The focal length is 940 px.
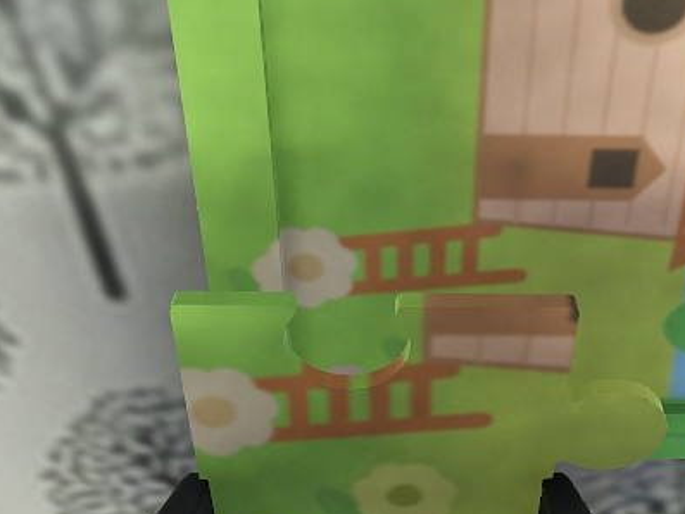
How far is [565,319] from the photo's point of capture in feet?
0.31

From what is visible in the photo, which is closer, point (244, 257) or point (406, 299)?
point (406, 299)

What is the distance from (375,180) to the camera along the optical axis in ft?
0.41

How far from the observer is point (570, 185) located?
4.80 inches

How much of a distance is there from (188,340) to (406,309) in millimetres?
23

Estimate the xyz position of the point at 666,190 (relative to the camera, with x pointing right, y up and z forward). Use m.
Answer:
(0.043, 0.009, 0.121)

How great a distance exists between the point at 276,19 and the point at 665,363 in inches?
3.06

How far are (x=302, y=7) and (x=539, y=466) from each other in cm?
6.1

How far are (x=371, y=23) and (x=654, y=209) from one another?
0.151 ft

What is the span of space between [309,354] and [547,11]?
0.208 feet

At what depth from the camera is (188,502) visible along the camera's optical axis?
0.11m

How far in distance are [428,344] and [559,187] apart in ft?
0.12

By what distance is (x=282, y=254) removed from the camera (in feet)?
0.43

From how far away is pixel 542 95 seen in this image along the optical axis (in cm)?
11.4

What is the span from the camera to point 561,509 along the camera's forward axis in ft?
0.34

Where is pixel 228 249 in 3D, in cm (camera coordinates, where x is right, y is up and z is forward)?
(-1.5, 0.1, 12.9)

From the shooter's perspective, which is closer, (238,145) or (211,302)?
(211,302)

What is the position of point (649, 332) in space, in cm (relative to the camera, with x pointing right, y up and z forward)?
(4.5, -1.1, 13.7)

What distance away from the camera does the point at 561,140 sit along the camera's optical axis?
0.12m

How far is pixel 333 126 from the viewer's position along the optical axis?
0.12 m

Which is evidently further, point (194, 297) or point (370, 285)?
point (370, 285)
